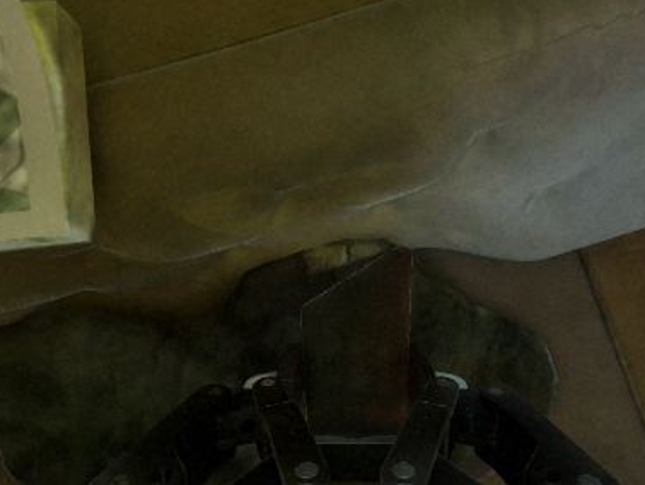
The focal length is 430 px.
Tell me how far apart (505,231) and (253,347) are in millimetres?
311

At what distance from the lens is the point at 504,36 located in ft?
0.837

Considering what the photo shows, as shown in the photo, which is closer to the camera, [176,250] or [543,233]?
[176,250]

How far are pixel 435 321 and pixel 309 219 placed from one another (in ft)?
0.623

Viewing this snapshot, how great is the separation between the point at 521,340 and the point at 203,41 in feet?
1.349

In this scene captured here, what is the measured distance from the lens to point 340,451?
124mm

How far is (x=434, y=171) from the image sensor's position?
35.1 centimetres

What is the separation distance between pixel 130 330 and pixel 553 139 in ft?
1.464

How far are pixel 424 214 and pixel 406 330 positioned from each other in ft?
0.948

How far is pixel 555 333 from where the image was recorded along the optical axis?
48.6 centimetres

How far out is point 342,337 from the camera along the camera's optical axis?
0.198m

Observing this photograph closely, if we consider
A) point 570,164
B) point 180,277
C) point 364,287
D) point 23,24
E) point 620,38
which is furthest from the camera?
point 180,277

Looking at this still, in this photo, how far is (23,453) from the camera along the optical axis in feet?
1.589

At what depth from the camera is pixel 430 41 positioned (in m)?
0.254

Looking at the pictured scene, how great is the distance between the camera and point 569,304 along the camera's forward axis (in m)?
0.495

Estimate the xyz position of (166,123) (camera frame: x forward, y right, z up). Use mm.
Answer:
(259, -89, 67)

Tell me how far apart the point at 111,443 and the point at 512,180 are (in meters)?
0.497

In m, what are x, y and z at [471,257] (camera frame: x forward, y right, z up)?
(0.518, 0.187, -0.019)

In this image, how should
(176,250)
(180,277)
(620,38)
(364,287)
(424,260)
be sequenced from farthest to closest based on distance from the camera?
1. (424,260)
2. (180,277)
3. (176,250)
4. (620,38)
5. (364,287)

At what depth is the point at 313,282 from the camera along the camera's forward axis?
1.580 ft

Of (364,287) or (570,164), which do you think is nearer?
(364,287)

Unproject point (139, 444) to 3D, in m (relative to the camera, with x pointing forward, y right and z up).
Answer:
(0.129, -0.054, -0.060)
